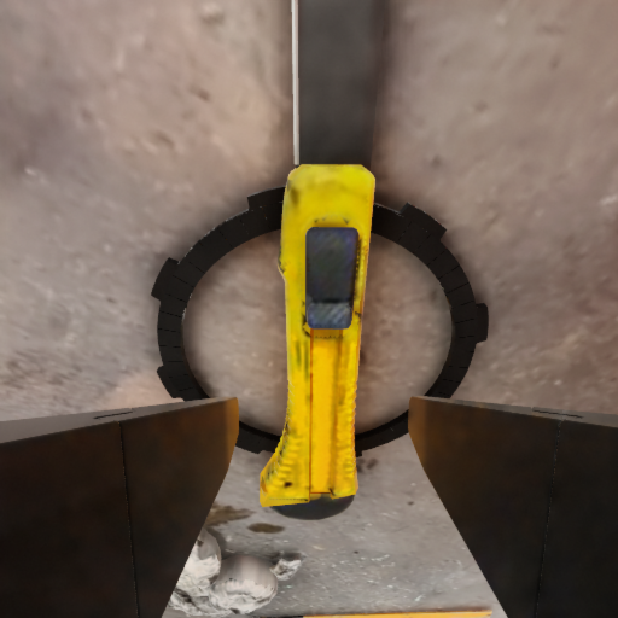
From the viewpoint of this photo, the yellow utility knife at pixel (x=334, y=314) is 0.10 meters away.
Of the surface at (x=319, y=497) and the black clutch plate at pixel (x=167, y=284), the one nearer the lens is the black clutch plate at pixel (x=167, y=284).
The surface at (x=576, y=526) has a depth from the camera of 0.04 meters.
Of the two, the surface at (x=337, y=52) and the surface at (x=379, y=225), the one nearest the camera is the surface at (x=337, y=52).
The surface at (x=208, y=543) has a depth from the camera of 0.19 meters.
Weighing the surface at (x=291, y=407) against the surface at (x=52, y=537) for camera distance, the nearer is the surface at (x=52, y=537).
